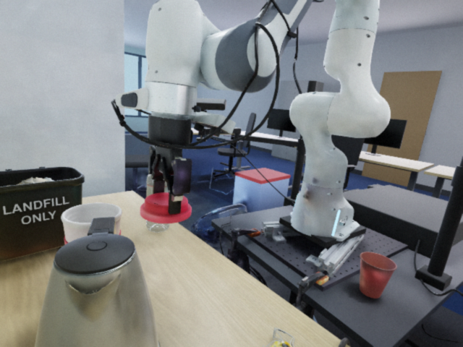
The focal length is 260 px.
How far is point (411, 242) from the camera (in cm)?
86.1
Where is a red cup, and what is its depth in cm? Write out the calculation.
Pixel: (377, 281)
Edges: (362, 293), (381, 255)
Apparent size = √((381 - 362)² + (293 - 255)²) = 42 px
Physical size ≈ 10.1 cm
Distance = focal length · physical size / apparent size = 260 · 10.1 / 42 = 62.5 cm
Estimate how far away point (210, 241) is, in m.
2.35
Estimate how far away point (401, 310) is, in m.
0.58
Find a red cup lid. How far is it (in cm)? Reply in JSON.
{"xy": [155, 204], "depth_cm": 46.9}
